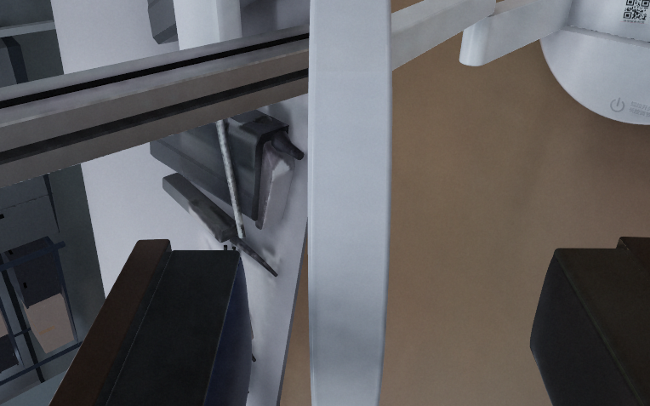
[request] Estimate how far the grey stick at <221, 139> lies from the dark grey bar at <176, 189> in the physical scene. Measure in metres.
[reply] 0.243 m
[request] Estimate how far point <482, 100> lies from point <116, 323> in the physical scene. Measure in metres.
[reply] 0.372 m
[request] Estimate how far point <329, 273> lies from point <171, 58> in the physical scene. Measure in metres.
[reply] 0.331 m
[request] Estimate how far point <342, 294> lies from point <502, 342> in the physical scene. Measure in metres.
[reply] 0.435 m
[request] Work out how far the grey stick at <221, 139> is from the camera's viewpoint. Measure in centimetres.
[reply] 62.0 cm
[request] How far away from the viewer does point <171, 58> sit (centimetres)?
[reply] 36.8 cm
